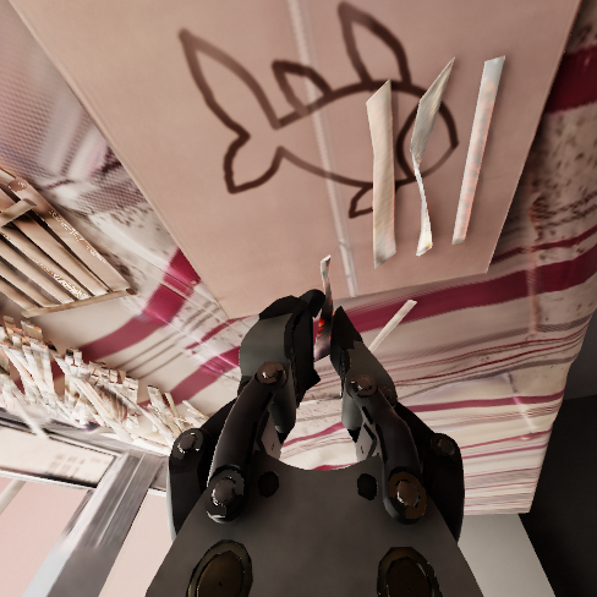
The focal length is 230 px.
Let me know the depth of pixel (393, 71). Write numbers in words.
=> nine centimetres
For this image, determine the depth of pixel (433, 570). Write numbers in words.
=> four centimetres
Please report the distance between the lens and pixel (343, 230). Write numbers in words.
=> thirteen centimetres
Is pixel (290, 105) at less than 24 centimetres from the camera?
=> yes
